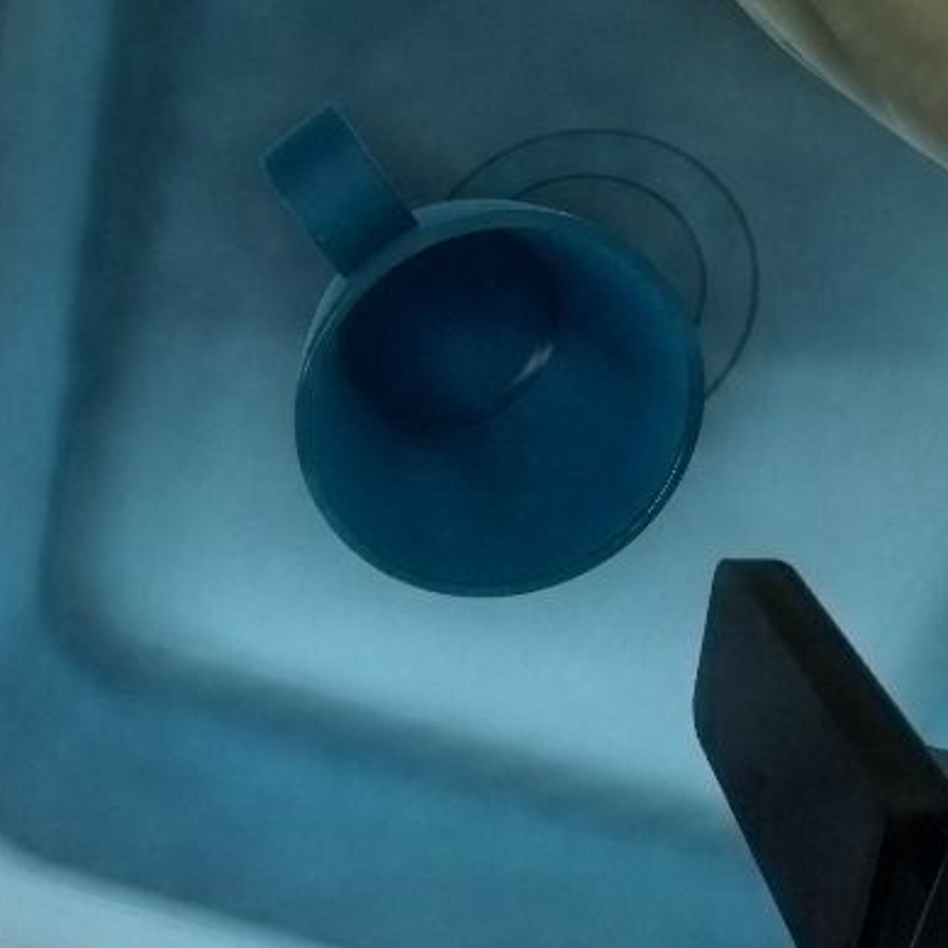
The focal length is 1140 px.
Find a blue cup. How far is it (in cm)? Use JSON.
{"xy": [491, 442], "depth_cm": 20.0}
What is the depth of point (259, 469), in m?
0.216
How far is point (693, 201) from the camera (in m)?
0.185
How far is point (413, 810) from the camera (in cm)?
22.2
